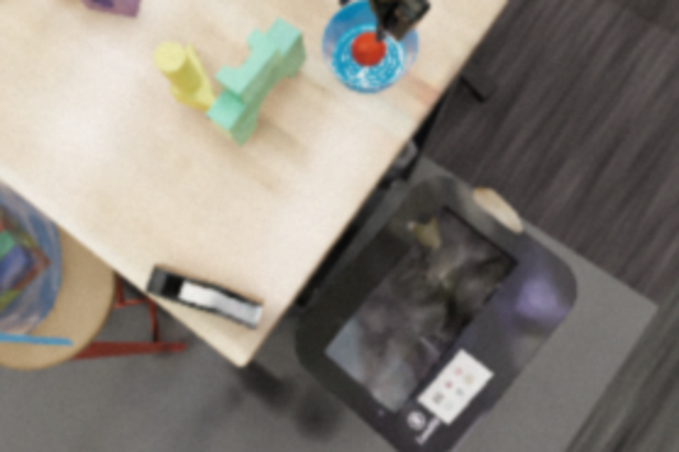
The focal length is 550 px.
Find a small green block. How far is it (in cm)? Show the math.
Pixel: (260, 72)
Opposite edges: (227, 94), (271, 41)
Size in the image = √((271 - 227)² + (94 - 41)²) = 69 px
True size ≈ 7.9 cm
Depth = focal length · true size / size in the image = 550 · 7.9 / 69 = 63.0 cm
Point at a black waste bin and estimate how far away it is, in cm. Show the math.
Pixel: (404, 296)
Opposite edges: (356, 414), (506, 227)
Size in the image = √((506 - 356)² + (414 - 227)²) = 240 px
True size ≈ 47.8 cm
Depth = focal length · true size / size in the image = 550 · 47.8 / 240 = 109.5 cm
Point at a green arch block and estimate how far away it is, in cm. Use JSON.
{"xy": [238, 123], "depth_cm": 68.0}
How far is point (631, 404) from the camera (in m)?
1.540
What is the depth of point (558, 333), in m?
1.590
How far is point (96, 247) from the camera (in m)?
0.744
